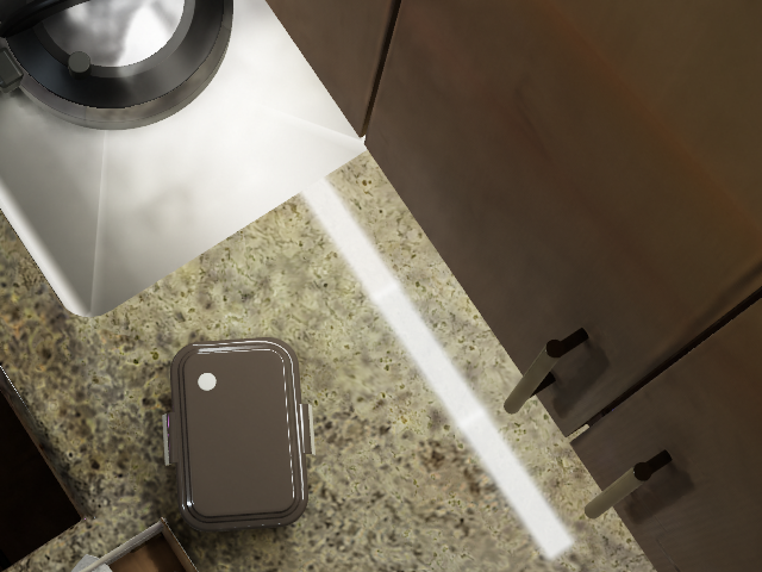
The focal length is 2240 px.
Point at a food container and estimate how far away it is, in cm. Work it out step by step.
Pixel: (249, 443)
Edge pixels: (231, 339), (245, 529)
Span in pixels = √((245 − 231)² + (529 − 339)²) = 191 px
Physical span ≈ 18.3 cm
Distance from the camera = focal length × physical span / span in pixels = 2240 × 18.3 / 191 = 214.6 cm
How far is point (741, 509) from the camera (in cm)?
133.8
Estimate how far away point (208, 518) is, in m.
2.123
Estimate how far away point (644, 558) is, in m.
2.216
